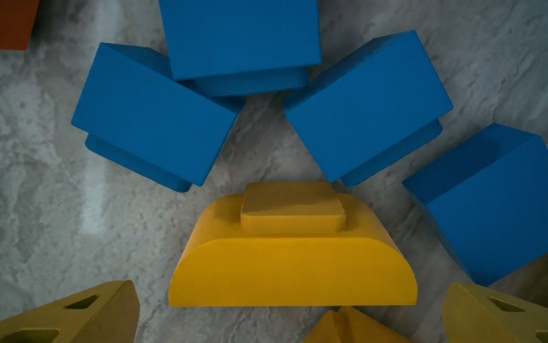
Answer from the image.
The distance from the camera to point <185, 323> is 0.133 metres.
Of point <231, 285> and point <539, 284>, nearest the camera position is point <231, 285>.
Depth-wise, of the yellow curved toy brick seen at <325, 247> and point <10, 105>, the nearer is the yellow curved toy brick seen at <325, 247>.
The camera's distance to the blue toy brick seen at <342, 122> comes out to 0.079 metres.
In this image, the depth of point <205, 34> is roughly 0.074 metres.
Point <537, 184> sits 0.092 metres from the camera.
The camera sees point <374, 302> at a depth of 0.093 metres.
